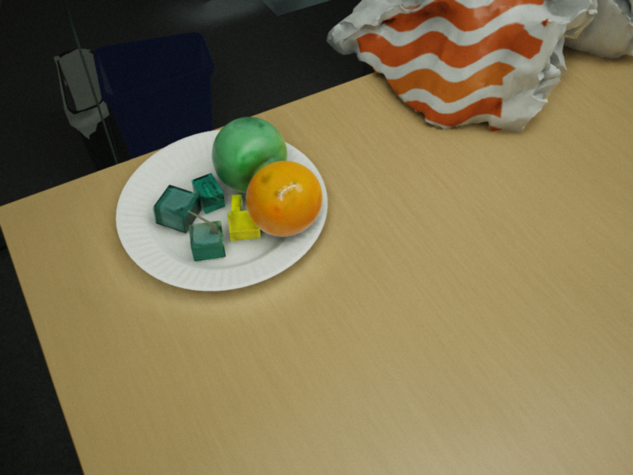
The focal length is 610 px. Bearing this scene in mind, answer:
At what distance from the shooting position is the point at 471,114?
75.7 centimetres

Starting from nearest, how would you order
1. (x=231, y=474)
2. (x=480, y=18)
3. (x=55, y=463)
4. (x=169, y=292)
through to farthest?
1. (x=231, y=474)
2. (x=169, y=292)
3. (x=480, y=18)
4. (x=55, y=463)

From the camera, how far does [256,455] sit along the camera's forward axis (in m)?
0.523

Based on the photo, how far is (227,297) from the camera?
61.8 cm

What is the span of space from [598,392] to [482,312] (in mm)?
126

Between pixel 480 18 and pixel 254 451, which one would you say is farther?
pixel 480 18

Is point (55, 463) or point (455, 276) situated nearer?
point (455, 276)

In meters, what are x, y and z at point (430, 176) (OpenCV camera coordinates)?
(0.136, -0.072, 0.725)

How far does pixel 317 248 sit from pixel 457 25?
1.083ft

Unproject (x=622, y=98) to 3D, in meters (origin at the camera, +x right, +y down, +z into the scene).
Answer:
(0.411, -0.186, 0.819)

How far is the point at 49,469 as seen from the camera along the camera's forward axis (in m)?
1.467

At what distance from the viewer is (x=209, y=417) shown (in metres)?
0.542

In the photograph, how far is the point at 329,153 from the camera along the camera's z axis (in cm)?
74.4

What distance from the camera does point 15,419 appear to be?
60.59 inches

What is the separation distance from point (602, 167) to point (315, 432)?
47.8 cm

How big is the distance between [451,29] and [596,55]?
27.0 centimetres

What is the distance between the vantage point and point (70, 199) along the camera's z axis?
691mm
